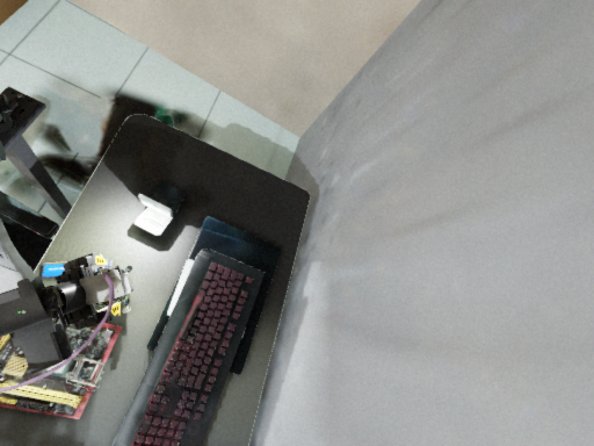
Relative to the camera, the phone stand near 152,217 sits at a depth of 29.2 inches.
The white strip near 188,264 lies at roughly 31.1 inches from the camera.
The distance of the phone stand near 152,217 from the mobile phone near 145,200 is about 4.4 inches.
Seen from the camera, the mobile phone near 145,200 lies at a depth of 25.3 inches.
The z-distance from the camera to the black keyboard near 189,335 is 28.2 inches.
Relative to the camera, the spot at 252,313 sits at a depth of 32.7 inches.
